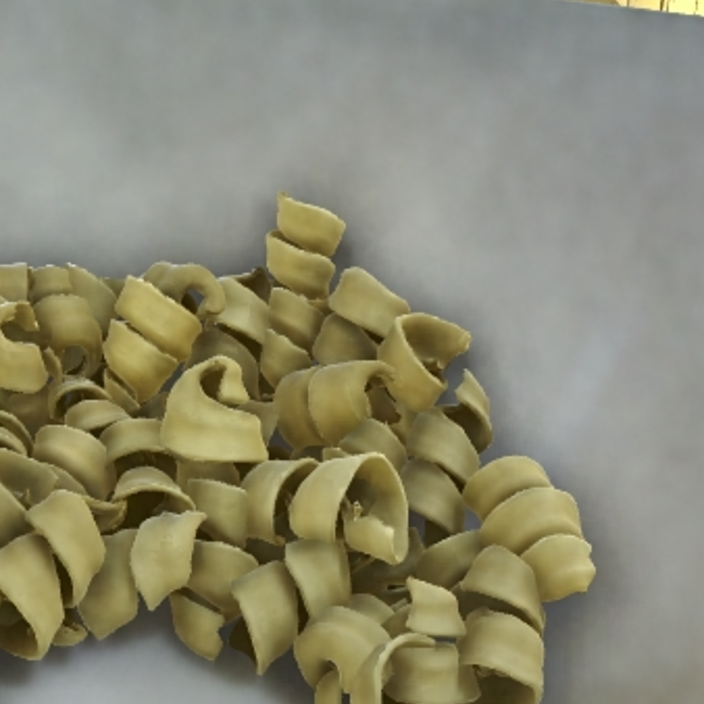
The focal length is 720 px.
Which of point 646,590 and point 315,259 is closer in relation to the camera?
point 646,590

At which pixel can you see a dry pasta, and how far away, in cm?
[309,519], 13.7 cm

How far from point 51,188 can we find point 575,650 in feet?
0.558

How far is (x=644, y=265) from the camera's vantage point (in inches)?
6.26

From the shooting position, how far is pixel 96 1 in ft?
0.604

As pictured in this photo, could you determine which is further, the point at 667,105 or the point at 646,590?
the point at 667,105

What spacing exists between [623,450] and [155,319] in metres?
0.107

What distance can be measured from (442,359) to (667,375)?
54 millimetres

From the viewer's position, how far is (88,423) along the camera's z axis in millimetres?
148

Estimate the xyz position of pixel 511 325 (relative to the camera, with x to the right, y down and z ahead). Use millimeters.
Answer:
(40, -7, 177)

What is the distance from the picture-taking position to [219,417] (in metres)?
0.143

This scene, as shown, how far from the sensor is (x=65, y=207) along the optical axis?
18.1cm

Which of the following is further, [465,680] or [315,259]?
[315,259]

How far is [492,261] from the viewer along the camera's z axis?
7.20 inches

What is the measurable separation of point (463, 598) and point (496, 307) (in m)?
0.076

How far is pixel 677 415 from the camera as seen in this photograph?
141 mm

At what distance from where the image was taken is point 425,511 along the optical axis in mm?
150

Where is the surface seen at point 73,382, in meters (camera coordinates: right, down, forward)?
(-0.062, 0.006, 0.153)
